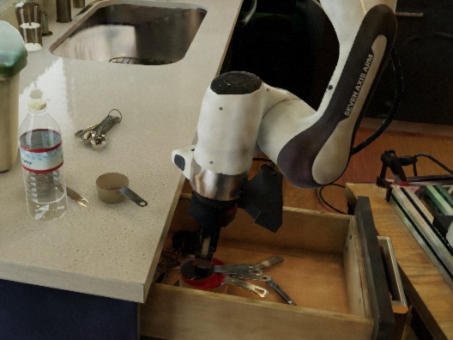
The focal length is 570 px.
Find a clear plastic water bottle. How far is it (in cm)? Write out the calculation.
Position in the image: (47, 154)
Edge pixels: (22, 167), (64, 163)
Apparent span = sqrt((64 - 22)**2 + (167 - 163)**2) = 42 px
Real span ~ 6.2 cm
Depth = focal length * real span / apparent span = 570 * 6.2 / 42 = 84.1 cm
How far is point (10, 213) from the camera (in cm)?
92.3
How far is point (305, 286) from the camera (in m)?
0.992
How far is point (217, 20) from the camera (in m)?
1.927
